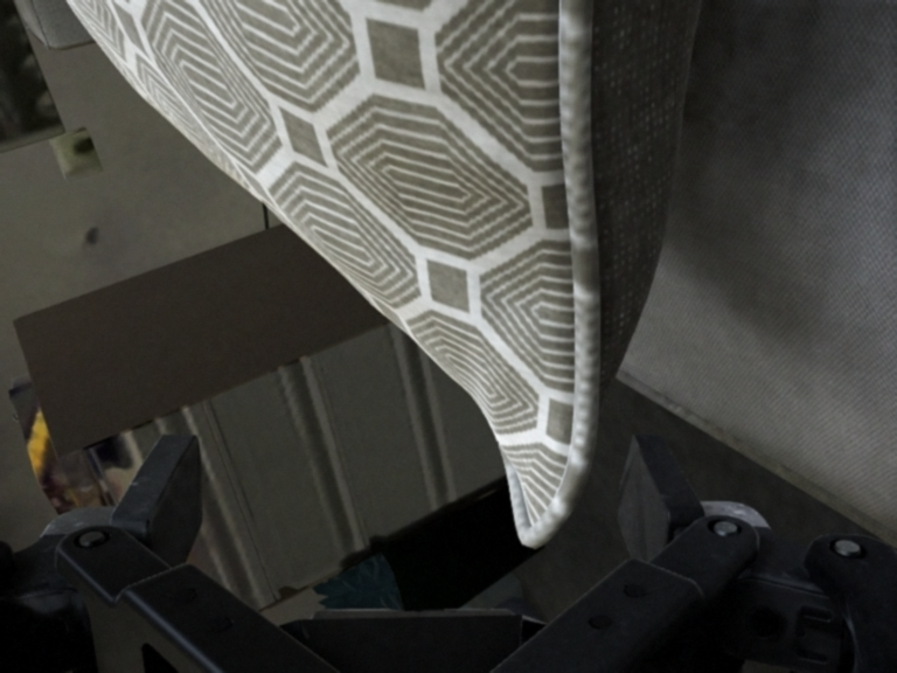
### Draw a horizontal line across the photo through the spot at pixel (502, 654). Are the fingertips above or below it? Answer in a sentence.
In the photo, the fingertips are above the spot at pixel (502, 654).

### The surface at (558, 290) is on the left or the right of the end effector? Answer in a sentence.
To bring the tool in line with the surface at (558, 290), nudge it right.

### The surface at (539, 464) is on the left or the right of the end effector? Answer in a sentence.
To bring the tool in line with the surface at (539, 464), nudge it right.

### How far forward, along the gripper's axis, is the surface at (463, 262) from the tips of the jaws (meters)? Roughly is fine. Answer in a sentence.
Along the tool axis, the surface at (463, 262) sits beyond the tool tip by 0.02 meters.

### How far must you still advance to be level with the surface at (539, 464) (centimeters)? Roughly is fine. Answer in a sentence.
The approach-axis offset between the TCP and the surface at (539, 464) is 3 centimeters.

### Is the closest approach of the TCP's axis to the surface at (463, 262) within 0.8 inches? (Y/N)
N.

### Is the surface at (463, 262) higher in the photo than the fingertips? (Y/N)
Y.

